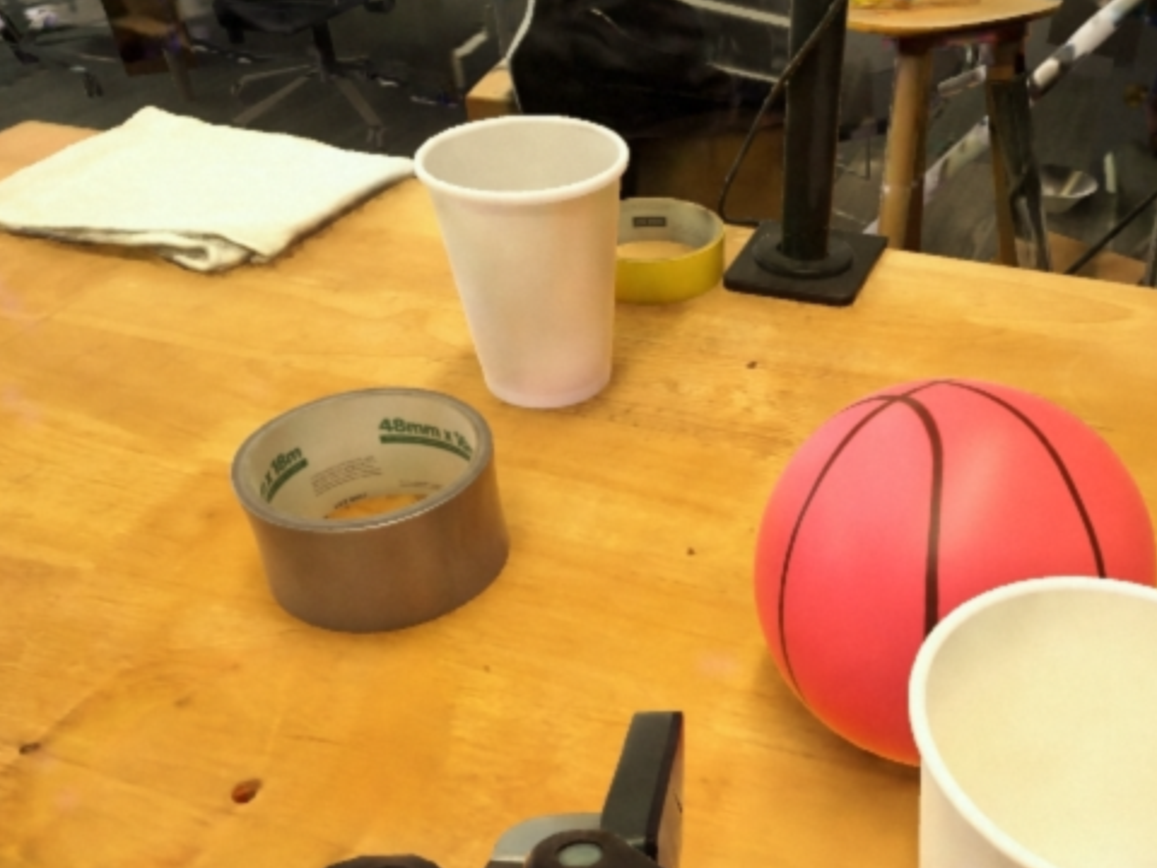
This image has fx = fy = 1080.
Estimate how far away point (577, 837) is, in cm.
11.3
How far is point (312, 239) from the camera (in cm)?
63.4
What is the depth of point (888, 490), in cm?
28.2
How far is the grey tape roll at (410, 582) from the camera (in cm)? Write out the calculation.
True span ≈ 8.5 cm
Opposite edges: (253, 534), (498, 485)
Span in the image = √((498 − 253)² + (534 − 485)²) = 250 px
Distance = focal length × true span ÷ span in the image = 1080 × 8.5 ÷ 250 = 36.7 cm
